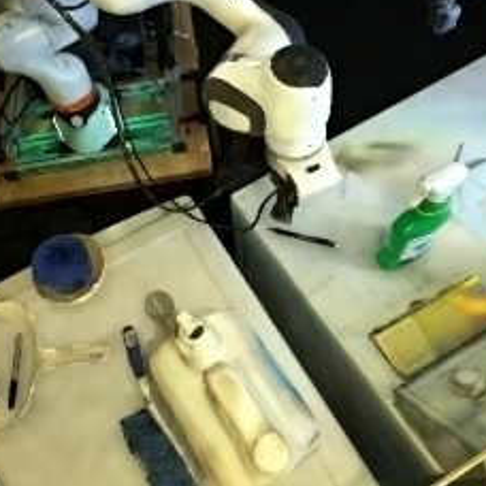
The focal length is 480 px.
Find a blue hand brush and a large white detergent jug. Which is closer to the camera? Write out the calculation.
Blue hand brush: pixel (137, 431), depth: about 73.4 cm
Large white detergent jug: pixel (209, 365), depth: about 60.7 cm
Depths: 60.7 < 73.4
Closer: large white detergent jug
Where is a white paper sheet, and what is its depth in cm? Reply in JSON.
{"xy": [482, 175], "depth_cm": 95.8}
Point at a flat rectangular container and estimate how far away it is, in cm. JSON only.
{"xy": [433, 335], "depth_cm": 82.4}
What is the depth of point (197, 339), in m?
0.59
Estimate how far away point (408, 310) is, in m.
0.87
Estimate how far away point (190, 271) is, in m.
0.89
